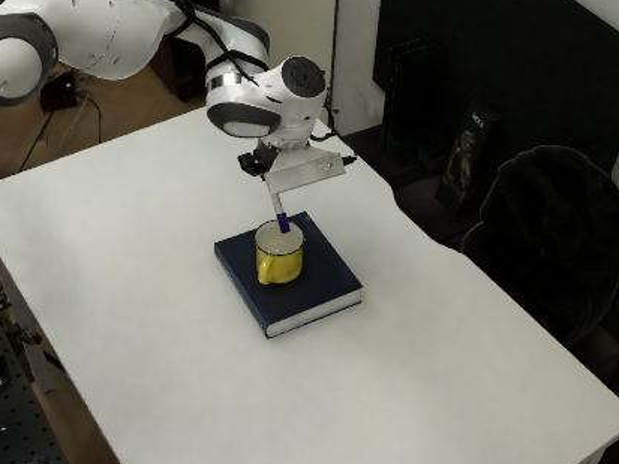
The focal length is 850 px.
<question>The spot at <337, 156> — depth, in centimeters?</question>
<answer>141 cm.</answer>
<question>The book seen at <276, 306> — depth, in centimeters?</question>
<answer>159 cm.</answer>
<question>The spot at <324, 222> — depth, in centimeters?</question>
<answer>182 cm.</answer>
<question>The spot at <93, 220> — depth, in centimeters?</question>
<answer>180 cm.</answer>
